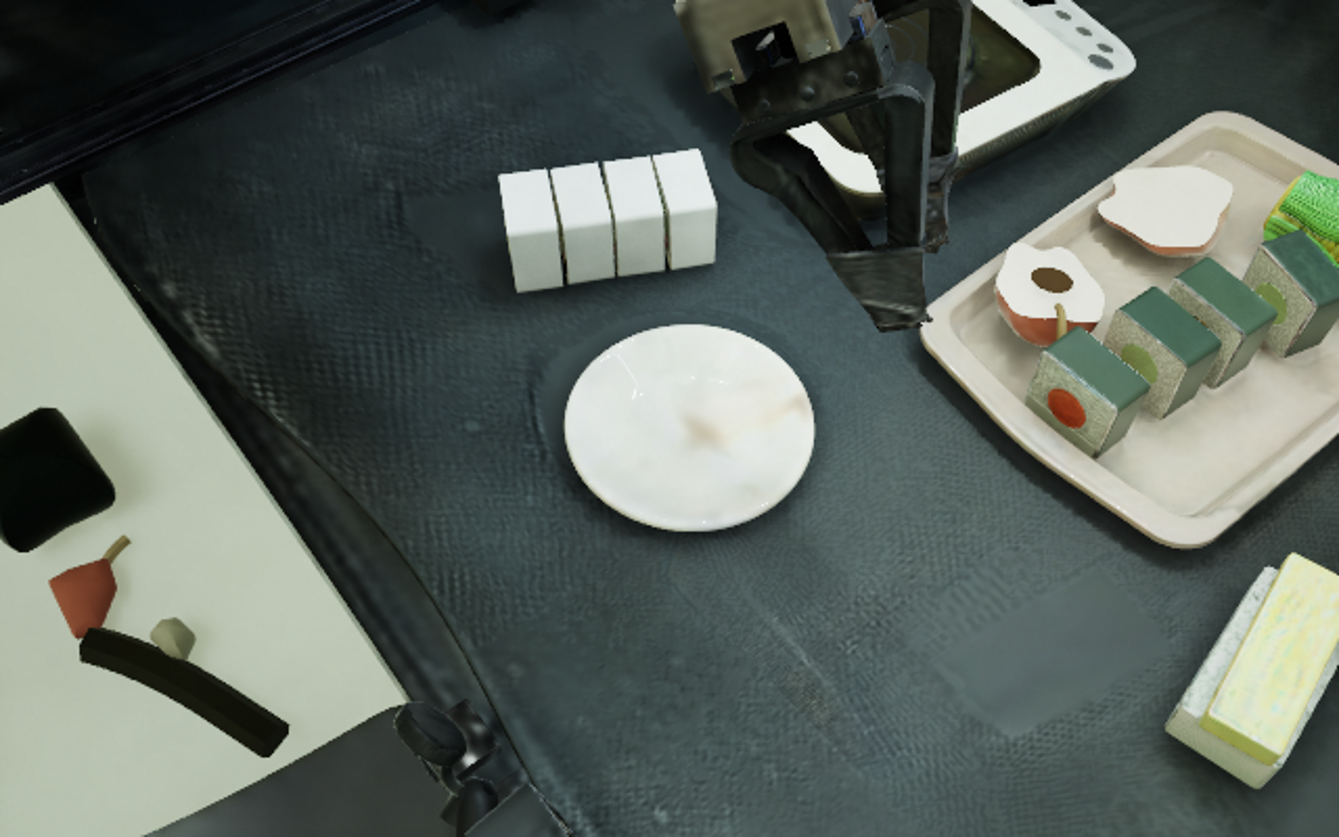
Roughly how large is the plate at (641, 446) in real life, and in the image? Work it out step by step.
Real size ≈ 9.9 cm
Edges: (564, 427), (813, 427)
Apparent size = 813 - 564 = 249 px
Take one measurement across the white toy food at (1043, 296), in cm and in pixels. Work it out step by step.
Real size ≈ 4.5 cm
Edges: (996, 291), (1104, 303)
Apparent size = √((1104 - 996)² + (303 - 291)²) = 109 px
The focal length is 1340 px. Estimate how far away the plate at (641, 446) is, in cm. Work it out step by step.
Distance from the camera = focal length · real size / apparent size = 1340 · 9.9 / 249 = 53.3 cm
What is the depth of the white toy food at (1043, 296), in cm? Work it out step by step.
Distance from the camera = focal length · real size / apparent size = 1340 · 4.5 / 109 = 55.3 cm
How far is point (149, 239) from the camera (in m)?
0.613
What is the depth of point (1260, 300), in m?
0.533
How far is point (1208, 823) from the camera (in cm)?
45.4
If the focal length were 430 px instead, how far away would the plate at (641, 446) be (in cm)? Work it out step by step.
Distance from the camera = focal length · real size / apparent size = 430 · 9.9 / 249 = 17.1 cm
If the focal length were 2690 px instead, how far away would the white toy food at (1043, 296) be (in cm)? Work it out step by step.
Distance from the camera = focal length · real size / apparent size = 2690 · 4.5 / 109 = 111.1 cm
